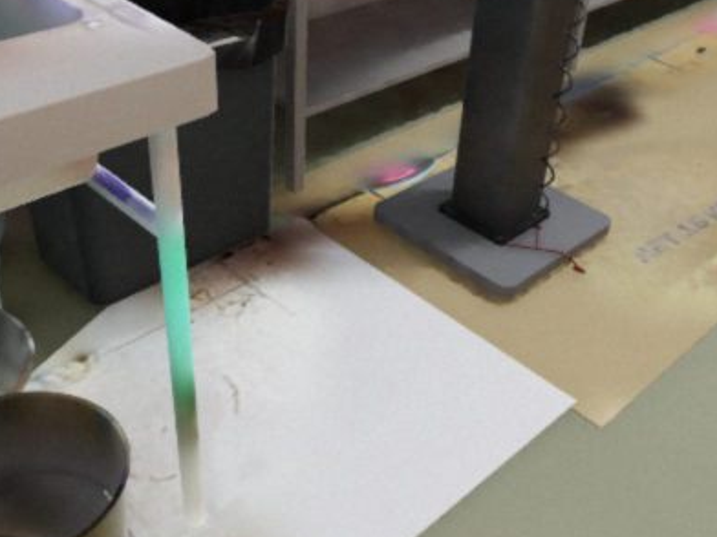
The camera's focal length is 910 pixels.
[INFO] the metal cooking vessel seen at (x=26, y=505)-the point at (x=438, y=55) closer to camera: The metal cooking vessel seen at (x=26, y=505).
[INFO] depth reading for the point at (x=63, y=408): 1.45 m.
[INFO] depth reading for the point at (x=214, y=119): 1.81 m.
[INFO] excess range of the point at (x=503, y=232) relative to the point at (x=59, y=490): 0.54 m.
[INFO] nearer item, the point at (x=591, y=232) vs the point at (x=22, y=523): The point at (x=22, y=523).
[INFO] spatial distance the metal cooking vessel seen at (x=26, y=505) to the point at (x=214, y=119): 0.78 m.
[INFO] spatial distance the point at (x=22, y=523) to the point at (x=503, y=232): 1.13 m.
